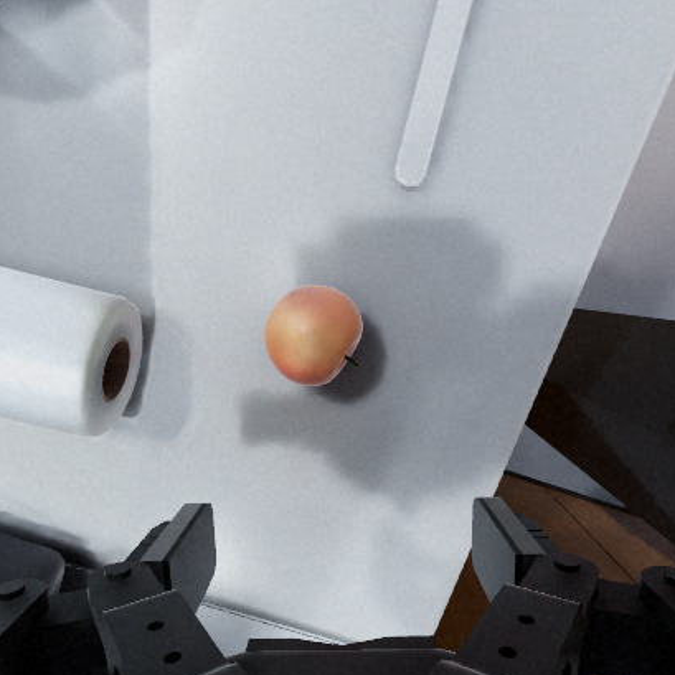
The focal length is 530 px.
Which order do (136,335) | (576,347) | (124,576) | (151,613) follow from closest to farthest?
(151,613), (124,576), (136,335), (576,347)

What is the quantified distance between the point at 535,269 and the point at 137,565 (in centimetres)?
23.1

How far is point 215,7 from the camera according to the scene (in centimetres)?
26.2

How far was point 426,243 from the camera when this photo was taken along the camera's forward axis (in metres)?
0.27

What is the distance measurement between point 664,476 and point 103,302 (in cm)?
41.6

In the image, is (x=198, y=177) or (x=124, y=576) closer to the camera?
(x=124, y=576)

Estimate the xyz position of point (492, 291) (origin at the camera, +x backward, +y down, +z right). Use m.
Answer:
(-0.272, -0.020, 0.078)

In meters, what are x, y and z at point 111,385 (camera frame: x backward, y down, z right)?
(-0.254, 0.025, -0.109)

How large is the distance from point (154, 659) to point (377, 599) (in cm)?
25.2

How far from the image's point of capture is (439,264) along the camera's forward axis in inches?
10.68

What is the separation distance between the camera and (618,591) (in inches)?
3.90

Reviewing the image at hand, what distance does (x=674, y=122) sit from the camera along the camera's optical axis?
1034 mm

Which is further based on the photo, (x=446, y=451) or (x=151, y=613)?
(x=446, y=451)

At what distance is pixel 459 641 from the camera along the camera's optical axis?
0.43 m

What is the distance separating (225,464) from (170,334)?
75 millimetres

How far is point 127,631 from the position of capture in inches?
2.94

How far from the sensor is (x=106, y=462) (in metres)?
0.28
